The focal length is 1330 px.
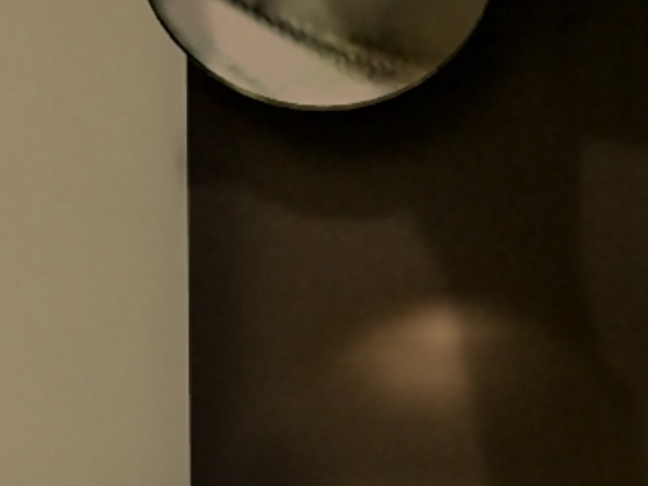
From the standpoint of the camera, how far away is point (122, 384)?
33.7cm

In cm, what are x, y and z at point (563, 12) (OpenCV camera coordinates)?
(5.1, -4.9, 27.7)

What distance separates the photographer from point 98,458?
13.13 inches

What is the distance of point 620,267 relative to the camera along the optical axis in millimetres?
268

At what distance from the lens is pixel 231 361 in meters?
0.260

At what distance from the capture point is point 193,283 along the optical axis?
0.262 meters

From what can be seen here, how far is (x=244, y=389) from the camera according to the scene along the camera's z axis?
259 mm

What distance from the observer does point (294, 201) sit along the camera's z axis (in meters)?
0.266

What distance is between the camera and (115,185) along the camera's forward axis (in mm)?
346

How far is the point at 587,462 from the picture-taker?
0.855ft

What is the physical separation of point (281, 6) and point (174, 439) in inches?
5.17

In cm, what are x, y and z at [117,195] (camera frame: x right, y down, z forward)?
(-5.3, -1.2, 34.6)

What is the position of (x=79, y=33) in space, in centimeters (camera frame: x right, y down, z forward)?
(-6.4, -5.5, 35.3)
